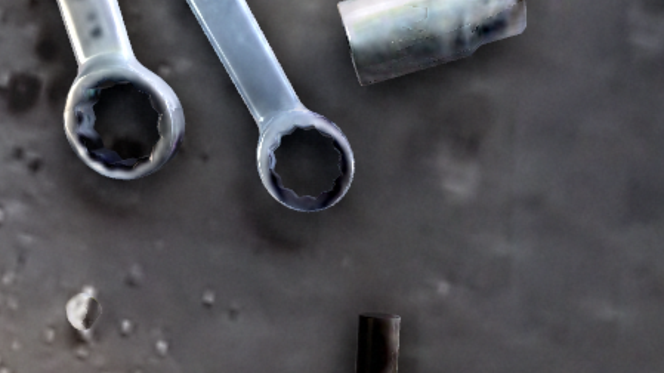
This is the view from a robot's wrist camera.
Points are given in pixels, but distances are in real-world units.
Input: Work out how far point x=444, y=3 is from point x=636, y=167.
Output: 2.7 in
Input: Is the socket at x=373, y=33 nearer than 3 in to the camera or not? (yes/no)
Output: No
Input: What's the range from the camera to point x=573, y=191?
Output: 7.5 in
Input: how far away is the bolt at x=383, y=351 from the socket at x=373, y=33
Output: 3.1 in
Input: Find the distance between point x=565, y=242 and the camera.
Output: 7.5 in
